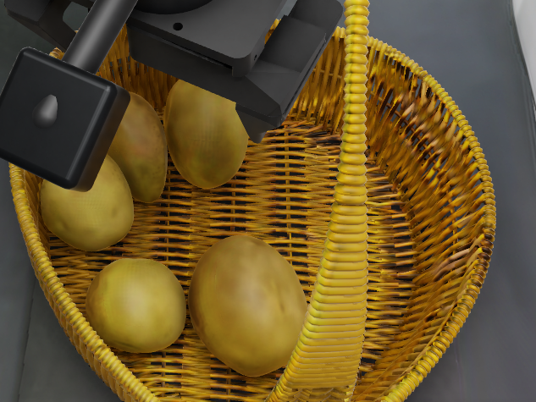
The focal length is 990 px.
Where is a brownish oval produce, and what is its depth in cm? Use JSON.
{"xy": [254, 317], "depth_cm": 48.7}
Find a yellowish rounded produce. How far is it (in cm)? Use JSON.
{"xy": [141, 323], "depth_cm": 49.2}
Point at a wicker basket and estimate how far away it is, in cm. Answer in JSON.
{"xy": [404, 356], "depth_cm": 49.2}
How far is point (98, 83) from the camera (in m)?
0.35
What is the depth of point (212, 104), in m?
0.55
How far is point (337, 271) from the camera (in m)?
0.31
